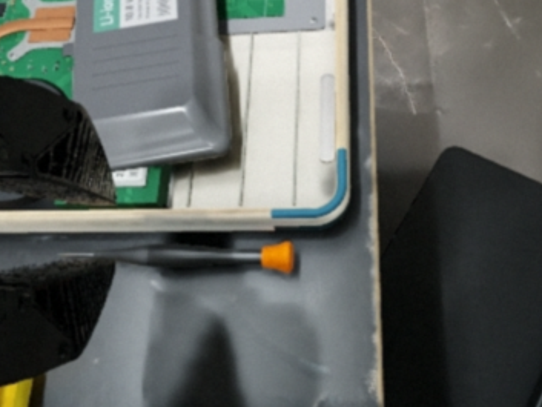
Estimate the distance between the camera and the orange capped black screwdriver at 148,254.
It's roughly 9.2 in from the lens.
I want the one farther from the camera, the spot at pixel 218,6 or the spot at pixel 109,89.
The spot at pixel 218,6 is further away.
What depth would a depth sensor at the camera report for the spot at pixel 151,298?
Depth: 9.3 in.
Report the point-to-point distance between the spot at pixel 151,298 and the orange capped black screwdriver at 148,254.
They're about 0.9 in apart.
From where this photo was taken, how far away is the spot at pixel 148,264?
It's 9.3 in away.
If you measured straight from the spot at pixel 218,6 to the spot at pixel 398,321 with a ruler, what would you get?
Approximately 20.6 in.
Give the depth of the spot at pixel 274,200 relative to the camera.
Looks like 9.3 in.
